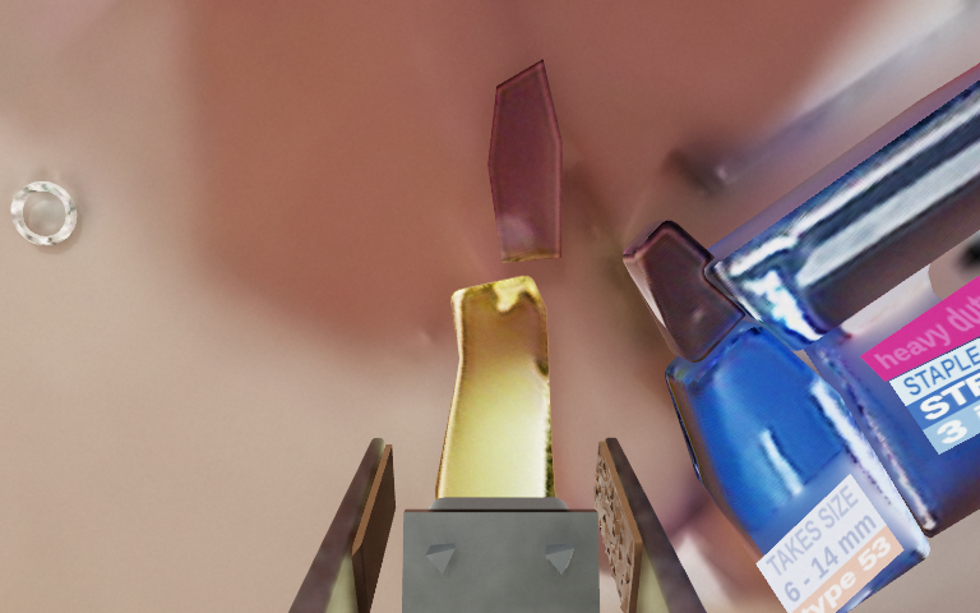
Across, is the small metal ring bigger than 3.7 cm?
Options: Yes | No
=> No
camera to the small metal ring distance pls
Options: 20 cm | 34 cm
=> 20 cm
Straight-line distance, the yellow utility knife at pixel (507, 456) to the small metal ring at pixel (26, 190)?
Options: 37 cm | 19 cm
=> 19 cm
distance camera the yellow utility knife at pixel (507, 456)
Options: 6 cm | 19 cm | 13 cm | 9 cm
=> 19 cm
